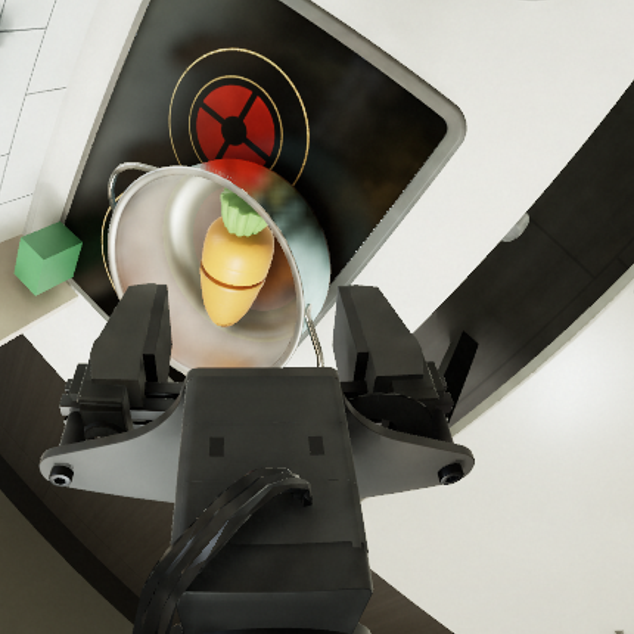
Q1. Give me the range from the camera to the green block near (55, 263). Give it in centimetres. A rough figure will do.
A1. The green block near (55, 263) sits about 37cm away.

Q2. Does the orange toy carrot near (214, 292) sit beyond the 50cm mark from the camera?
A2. No

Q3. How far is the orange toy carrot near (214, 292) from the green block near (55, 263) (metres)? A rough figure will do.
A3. Best guess: 0.15m.

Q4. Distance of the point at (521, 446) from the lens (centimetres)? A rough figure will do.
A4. Approximately 45cm.

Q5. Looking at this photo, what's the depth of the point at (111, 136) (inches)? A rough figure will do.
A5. It's about 13in away.

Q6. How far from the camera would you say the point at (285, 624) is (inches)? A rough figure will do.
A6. It's roughly 3in from the lens.

